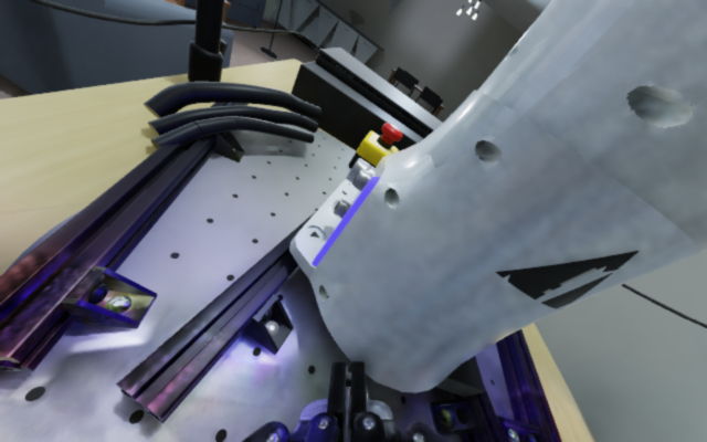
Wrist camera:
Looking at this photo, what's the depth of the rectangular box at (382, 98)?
473 mm
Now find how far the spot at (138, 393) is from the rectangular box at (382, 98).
532 mm
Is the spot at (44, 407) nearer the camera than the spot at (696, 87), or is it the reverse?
the spot at (696, 87)
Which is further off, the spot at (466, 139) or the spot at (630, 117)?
the spot at (466, 139)
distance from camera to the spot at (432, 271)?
101 mm
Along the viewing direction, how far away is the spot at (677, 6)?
53 mm
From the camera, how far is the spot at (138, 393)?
98 mm
